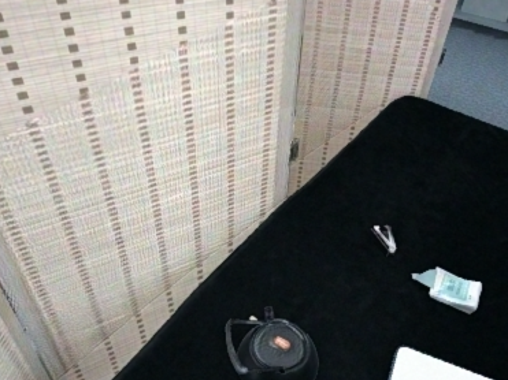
Hey, how wide's the black teapot at (x=277, y=342)? Tell me briefly.
=> To fit around the black teapot at (x=277, y=342), the fingers should spread 2.6 in.
Give me the depth of the black teapot at (x=277, y=342). Tell me briefly.
=> Seen from the camera, the black teapot at (x=277, y=342) lies at a depth of 23.9 in.
